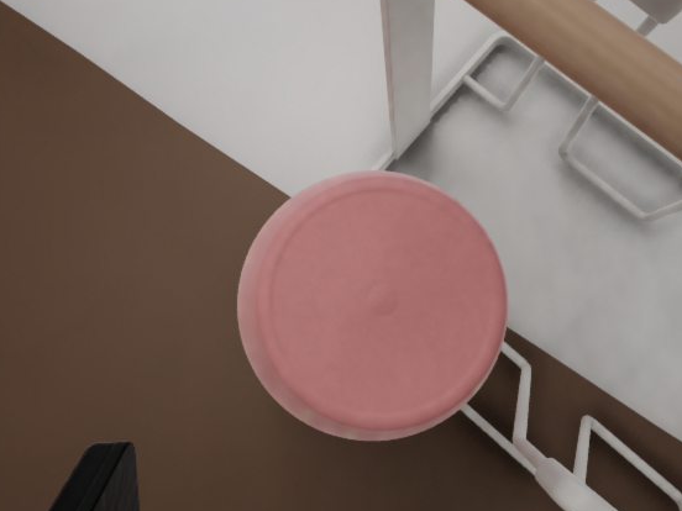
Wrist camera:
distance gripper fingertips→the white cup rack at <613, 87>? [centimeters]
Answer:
7.8 cm
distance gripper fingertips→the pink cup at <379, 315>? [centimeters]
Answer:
3.9 cm
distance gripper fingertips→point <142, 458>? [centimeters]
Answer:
21.4 cm
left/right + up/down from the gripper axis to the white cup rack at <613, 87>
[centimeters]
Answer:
4.1 cm to the right, 5.6 cm up
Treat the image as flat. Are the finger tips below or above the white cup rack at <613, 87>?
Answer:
below
